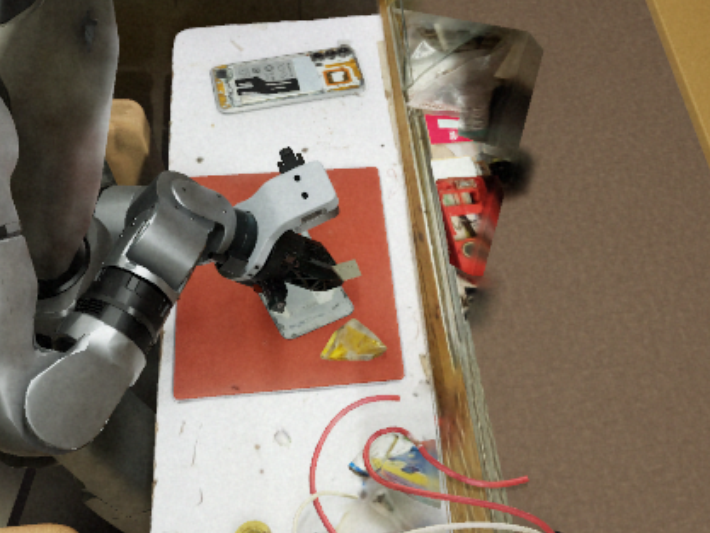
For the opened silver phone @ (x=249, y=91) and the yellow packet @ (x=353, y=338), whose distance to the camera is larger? opened silver phone
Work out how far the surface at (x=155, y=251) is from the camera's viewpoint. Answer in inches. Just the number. 29.1
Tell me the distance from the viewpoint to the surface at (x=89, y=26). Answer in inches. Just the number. 30.2
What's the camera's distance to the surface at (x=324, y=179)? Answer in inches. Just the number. 32.7
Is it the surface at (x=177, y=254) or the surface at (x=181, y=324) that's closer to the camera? surface at (x=177, y=254)
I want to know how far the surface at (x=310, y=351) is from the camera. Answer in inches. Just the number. 36.9
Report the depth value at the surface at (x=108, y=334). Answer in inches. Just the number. 27.6
